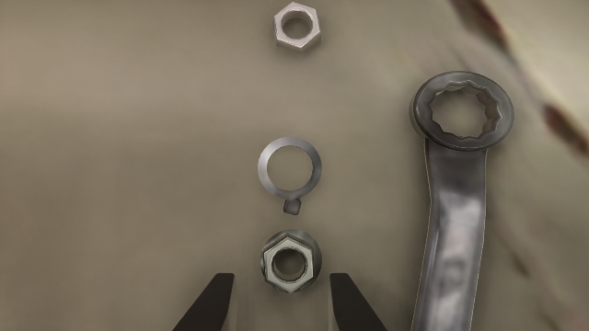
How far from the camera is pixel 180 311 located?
0.481 feet

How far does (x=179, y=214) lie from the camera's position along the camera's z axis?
147 mm

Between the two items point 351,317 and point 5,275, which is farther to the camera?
point 5,275

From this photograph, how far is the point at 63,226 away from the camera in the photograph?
14.4 centimetres

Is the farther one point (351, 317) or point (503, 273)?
point (503, 273)

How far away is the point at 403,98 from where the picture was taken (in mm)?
150

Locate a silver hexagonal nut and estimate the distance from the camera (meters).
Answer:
[316, 29], 0.149 meters

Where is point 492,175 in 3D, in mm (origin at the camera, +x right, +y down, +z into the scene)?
(49, 2, 149)

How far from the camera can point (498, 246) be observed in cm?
14.9

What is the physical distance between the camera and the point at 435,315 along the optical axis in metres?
0.129

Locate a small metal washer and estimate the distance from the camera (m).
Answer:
[292,206], 0.146 m

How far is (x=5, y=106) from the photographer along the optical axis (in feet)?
0.483

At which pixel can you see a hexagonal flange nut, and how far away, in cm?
[311, 267], 14.1 cm

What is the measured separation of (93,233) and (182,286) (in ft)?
0.083

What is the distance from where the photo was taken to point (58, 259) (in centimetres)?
14.4

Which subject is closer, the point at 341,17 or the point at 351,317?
the point at 351,317

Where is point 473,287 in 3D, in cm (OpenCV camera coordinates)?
(3.9, 2.7, 13.0)

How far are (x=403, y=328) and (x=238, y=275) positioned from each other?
0.043 meters

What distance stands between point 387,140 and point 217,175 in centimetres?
4.3

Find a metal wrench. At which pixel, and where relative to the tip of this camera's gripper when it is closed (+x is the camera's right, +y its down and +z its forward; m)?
(444, 156), offset (0.038, -0.030, 0.006)

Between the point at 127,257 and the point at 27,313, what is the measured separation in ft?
0.088
